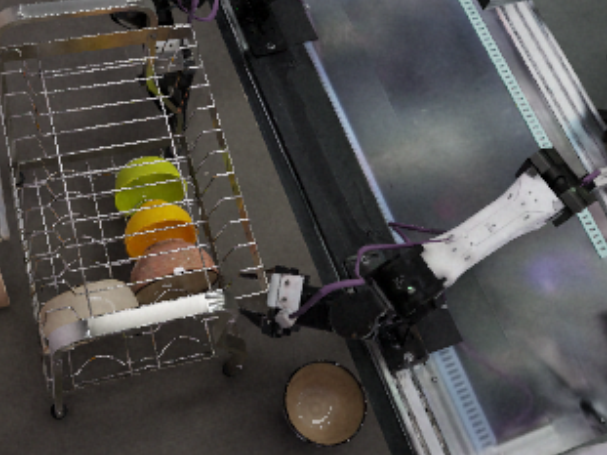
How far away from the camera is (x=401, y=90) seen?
1.46 meters

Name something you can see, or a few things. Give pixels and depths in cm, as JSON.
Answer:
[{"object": "beige-brown bowl", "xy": [324, 393], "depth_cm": 118.7}, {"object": "silver dish rack", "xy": [96, 4], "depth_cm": 87.5}]

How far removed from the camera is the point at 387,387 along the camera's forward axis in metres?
1.24

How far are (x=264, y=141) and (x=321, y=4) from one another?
1.075 ft

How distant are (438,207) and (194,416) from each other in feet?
1.84

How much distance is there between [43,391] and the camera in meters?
1.09

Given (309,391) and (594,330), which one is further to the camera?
(594,330)

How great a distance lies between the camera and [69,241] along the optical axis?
118.8 cm

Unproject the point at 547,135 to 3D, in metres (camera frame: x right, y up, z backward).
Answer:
(0.450, 0.171, -1.496)

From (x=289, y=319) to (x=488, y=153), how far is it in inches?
26.54

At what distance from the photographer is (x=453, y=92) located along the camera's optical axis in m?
1.48

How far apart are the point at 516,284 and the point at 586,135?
1.162 feet

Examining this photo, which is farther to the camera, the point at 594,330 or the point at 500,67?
the point at 500,67

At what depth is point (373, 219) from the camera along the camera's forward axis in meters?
1.33

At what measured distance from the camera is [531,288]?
1.36 meters

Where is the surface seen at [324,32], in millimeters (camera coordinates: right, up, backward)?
(37, 368, -1466)

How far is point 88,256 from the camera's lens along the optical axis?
118.7 cm

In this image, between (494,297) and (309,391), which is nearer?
(309,391)
